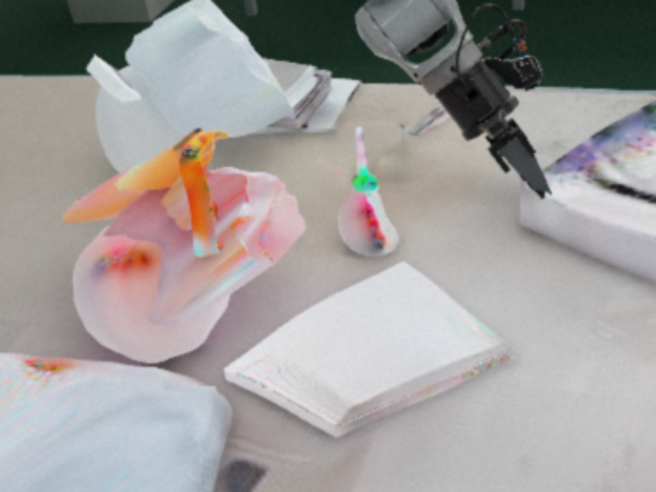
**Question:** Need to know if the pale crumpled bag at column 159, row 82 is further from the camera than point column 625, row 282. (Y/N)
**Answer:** Y

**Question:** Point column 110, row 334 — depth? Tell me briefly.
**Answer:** Depth: 91.6 cm.

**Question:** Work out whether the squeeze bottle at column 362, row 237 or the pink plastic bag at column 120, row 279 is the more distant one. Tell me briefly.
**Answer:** The squeeze bottle is deeper.

